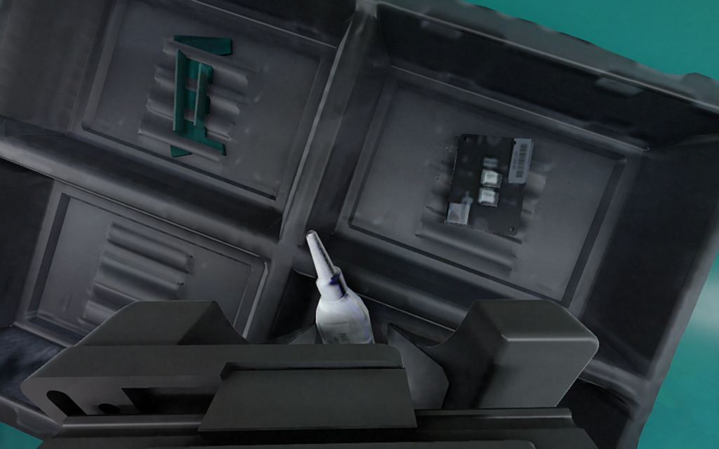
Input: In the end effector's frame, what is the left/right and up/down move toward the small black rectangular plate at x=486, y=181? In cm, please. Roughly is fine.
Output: 9 cm right, 9 cm up.
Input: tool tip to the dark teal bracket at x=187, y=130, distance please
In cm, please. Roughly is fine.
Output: 20 cm.
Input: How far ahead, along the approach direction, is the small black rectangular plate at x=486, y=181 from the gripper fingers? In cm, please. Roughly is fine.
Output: 4 cm.
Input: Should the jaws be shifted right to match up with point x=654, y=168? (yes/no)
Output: Yes.
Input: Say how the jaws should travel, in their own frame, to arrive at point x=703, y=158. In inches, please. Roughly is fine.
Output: 8 in right, 4 in up, 1 in forward.
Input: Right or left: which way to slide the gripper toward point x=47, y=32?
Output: Left.
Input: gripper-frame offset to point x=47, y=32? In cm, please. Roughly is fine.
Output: 22 cm left, 19 cm up, 10 cm forward.
